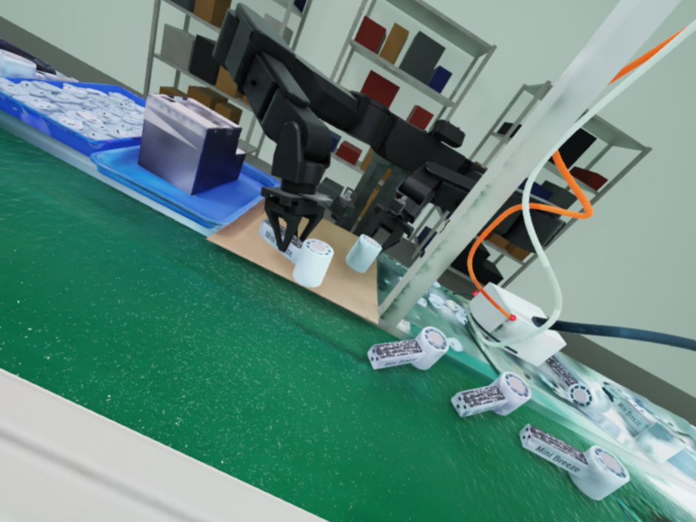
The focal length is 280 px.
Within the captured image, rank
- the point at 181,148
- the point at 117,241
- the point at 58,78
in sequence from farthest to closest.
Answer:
the point at 58,78 > the point at 181,148 > the point at 117,241

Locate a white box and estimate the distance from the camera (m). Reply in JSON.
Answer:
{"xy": [534, 345], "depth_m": 0.695}

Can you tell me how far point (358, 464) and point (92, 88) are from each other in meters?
0.96

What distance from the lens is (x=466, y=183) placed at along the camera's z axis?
632 millimetres

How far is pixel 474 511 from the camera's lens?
1.212ft

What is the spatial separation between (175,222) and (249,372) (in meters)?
0.32

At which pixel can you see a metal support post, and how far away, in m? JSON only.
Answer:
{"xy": [634, 19], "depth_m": 0.304}

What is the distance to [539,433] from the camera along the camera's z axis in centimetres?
50.3

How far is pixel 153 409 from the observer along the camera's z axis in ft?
0.91

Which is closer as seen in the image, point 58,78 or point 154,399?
point 154,399

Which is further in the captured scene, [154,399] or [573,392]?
[573,392]

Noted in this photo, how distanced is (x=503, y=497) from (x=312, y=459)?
29.1 cm

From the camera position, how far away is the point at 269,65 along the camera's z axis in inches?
16.85

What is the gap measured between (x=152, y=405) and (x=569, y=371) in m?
0.86

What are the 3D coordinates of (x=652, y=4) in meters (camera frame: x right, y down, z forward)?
(0.321, -0.273, 0.297)

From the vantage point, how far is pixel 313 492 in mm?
296

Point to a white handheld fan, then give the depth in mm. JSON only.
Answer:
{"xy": [598, 469], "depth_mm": 472}

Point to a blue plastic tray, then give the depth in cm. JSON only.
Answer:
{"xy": [212, 206], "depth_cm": 55.4}

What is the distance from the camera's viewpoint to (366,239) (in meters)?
0.56

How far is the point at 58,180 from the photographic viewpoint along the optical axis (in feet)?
1.44

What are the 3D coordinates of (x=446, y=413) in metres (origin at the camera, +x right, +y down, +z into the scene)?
(0.161, 0.251, 0.477)
